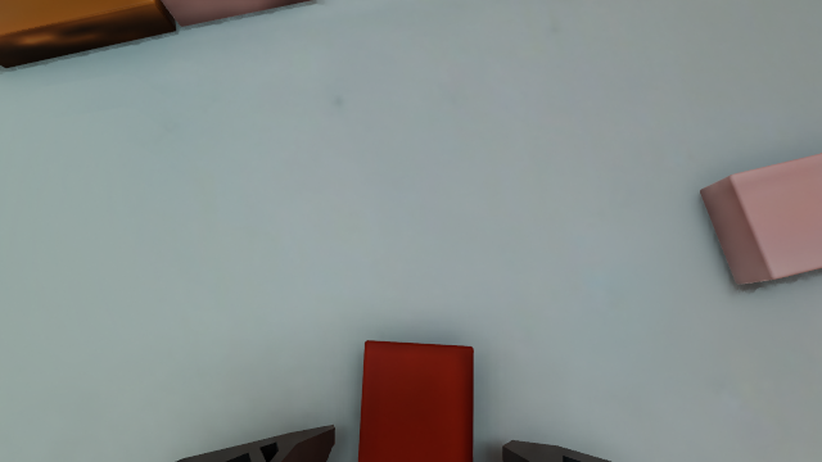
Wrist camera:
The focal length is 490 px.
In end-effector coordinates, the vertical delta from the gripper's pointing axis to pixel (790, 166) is 7.2 cm up.
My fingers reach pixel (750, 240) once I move 8.6 cm right, 5.2 cm up and 1.8 cm forward.
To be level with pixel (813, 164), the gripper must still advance 2.3 cm.
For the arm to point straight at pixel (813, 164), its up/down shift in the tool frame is 7.2 cm up.
